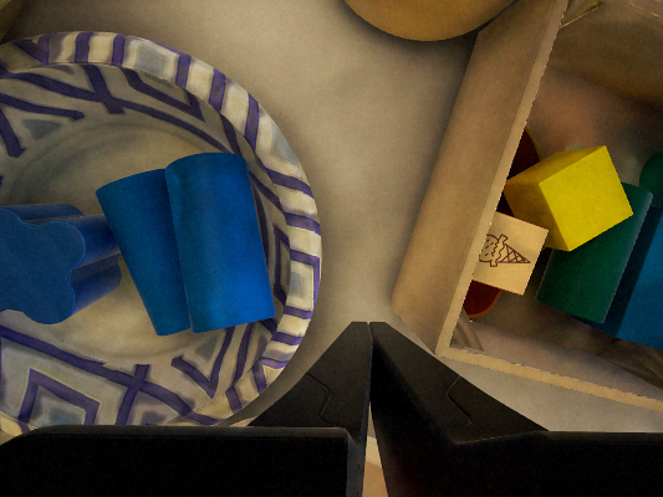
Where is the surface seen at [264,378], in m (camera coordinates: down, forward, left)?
(0.049, 0.161, 0.025)

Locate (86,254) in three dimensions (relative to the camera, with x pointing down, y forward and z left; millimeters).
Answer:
(2, 143, 82)

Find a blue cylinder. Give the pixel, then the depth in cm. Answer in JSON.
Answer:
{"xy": [217, 269], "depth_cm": 13.9}

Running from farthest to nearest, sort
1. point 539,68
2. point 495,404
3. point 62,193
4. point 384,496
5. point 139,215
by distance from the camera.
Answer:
point 384,496
point 62,193
point 139,215
point 539,68
point 495,404

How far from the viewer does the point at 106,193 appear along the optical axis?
0.153 metres

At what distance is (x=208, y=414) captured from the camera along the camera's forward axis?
15.9cm

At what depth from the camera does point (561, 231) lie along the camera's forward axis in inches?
6.14

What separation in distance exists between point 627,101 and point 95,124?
235 millimetres

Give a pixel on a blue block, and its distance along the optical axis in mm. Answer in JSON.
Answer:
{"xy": [18, 265], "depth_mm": 141}

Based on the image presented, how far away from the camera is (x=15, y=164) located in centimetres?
16.6

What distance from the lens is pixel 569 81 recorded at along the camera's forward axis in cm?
19.3

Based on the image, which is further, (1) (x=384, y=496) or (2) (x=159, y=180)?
(1) (x=384, y=496)

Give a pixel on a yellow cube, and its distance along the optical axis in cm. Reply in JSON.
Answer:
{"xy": [596, 194], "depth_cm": 15.5}

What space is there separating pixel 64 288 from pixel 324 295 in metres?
0.102

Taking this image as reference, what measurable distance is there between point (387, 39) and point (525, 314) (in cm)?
14.4

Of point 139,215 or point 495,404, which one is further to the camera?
point 139,215

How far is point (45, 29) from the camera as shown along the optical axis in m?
0.170

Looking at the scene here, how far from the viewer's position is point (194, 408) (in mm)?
160

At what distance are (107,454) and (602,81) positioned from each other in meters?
0.228

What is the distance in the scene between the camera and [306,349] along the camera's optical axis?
201 mm
